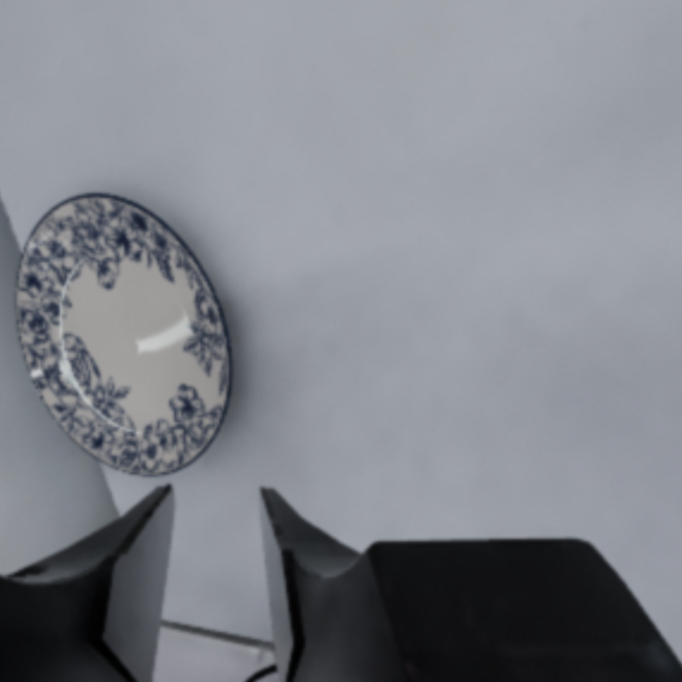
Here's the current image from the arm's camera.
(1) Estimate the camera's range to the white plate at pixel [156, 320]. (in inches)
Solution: The white plate at pixel [156, 320] lies at roughly 11.6 in from the camera.
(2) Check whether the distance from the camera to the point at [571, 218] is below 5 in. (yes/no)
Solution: no
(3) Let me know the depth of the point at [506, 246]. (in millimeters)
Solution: From the viewpoint of this photo, the point at [506, 246] is 249 mm away.
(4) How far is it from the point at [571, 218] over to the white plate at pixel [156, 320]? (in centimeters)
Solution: As the crow flies, the point at [571, 218] to the white plate at pixel [156, 320] is 25.2 cm.
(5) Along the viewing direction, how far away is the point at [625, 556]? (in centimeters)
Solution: Seen from the camera, the point at [625, 556] lies at a depth of 25.6 cm.
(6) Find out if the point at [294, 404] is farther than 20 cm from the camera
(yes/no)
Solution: yes
